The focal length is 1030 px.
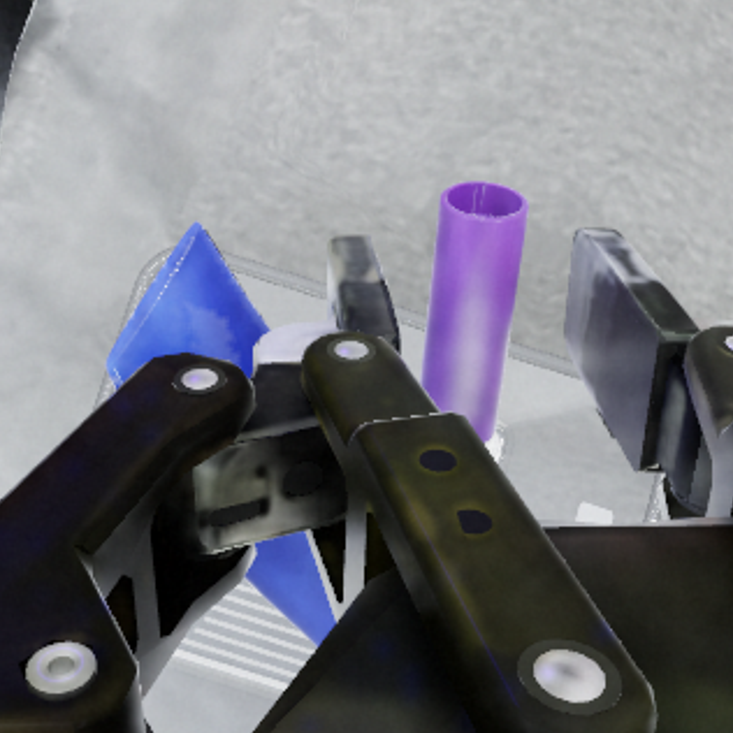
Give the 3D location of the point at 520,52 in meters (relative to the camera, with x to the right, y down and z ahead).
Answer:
(0.040, -0.082, 0.267)

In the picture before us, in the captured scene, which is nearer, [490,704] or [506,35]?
[490,704]

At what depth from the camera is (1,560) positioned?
89 mm

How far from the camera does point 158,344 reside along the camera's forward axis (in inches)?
6.87

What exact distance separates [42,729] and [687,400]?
0.290 feet

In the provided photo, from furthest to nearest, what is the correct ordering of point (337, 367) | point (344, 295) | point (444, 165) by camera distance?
point (444, 165) → point (344, 295) → point (337, 367)

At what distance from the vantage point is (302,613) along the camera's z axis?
8.54 inches

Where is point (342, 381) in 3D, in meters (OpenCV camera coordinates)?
(-0.003, 0.002, 0.117)

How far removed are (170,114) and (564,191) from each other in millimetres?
104

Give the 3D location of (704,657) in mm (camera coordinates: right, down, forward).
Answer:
(27, 23, 86)

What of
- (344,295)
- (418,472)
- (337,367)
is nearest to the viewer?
(418,472)

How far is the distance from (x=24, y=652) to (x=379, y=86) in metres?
0.21

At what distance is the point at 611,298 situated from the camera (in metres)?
0.15

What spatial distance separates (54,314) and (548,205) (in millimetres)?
129

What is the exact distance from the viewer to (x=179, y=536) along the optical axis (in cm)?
12.2

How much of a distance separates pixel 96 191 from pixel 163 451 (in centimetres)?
16.5

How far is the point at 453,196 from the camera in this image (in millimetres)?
164

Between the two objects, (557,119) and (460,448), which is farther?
(557,119)

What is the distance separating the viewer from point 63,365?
251 mm

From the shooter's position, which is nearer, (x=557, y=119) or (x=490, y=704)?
(x=490, y=704)

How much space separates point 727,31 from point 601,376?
0.16 metres

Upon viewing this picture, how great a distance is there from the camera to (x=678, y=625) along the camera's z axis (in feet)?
0.29

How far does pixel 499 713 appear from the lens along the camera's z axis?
0.239ft
